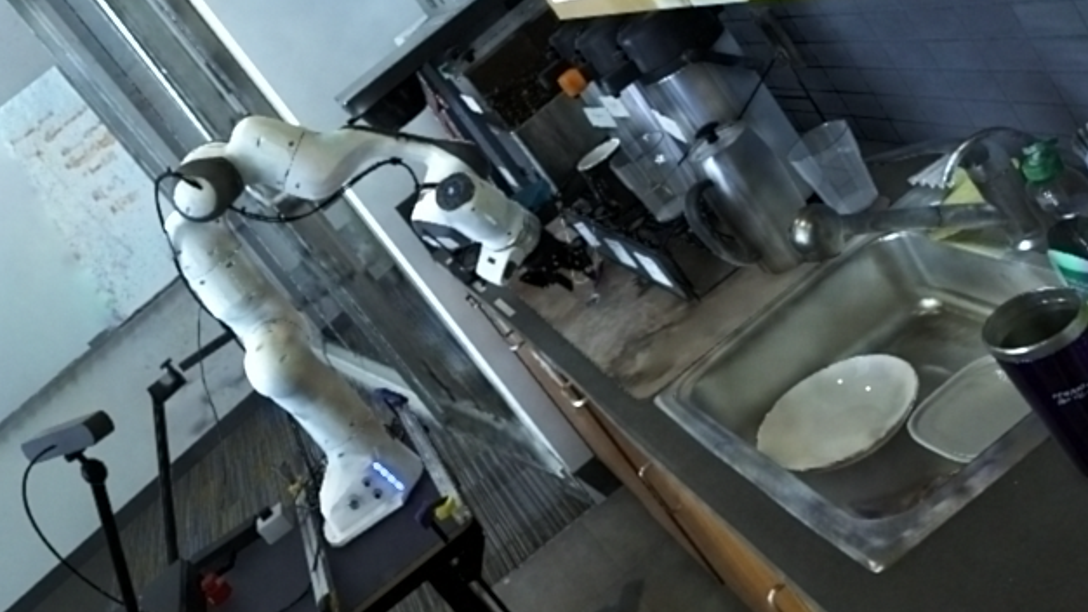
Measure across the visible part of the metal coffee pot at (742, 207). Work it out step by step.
Actual size: about 15.2 cm
Edges: (700, 238), (788, 175)
Size in the image = sqrt((788 - 700)^2 + (238 - 175)^2) = 108 px
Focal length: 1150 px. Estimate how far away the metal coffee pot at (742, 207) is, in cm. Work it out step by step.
Depth = focal length * actual size / size in the image = 1150 * 15.2 / 108 = 161.9 cm
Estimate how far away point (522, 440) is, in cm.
362.0
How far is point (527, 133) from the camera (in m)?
2.169
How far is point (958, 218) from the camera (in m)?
1.304
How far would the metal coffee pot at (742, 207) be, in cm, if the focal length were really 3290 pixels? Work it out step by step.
Depth = focal length * actual size / size in the image = 3290 * 15.2 / 108 = 463.0 cm
